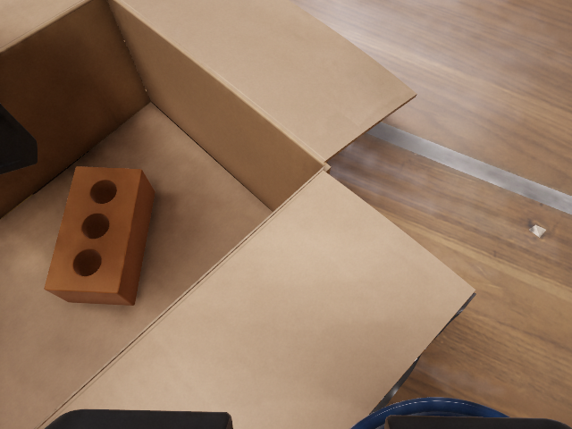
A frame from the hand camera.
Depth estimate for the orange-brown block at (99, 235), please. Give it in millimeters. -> ~381 mm
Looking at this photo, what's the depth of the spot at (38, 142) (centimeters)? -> ~37.7 cm
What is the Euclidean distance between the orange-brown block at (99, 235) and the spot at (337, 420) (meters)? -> ~0.259 m
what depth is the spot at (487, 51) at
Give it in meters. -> ~0.474 m
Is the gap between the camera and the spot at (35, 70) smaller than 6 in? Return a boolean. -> False
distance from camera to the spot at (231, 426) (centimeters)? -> ~5.1 cm
